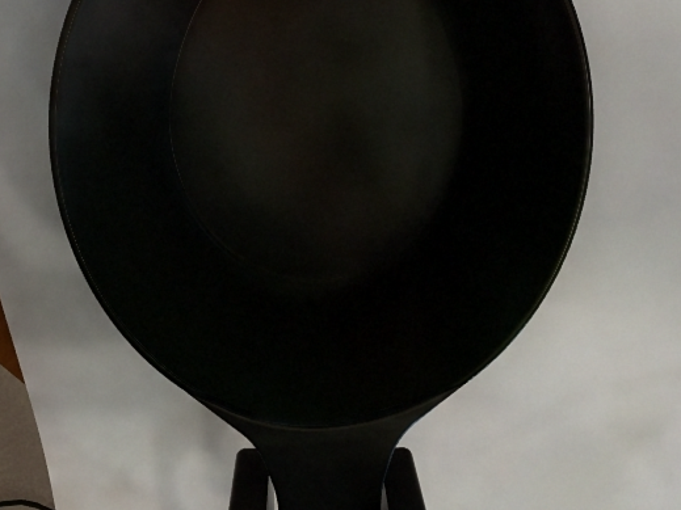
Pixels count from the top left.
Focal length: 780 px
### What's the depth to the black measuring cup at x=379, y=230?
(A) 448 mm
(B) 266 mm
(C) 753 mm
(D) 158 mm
D

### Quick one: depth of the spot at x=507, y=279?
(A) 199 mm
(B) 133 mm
B

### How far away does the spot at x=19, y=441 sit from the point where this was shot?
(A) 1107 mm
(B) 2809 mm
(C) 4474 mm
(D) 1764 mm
A

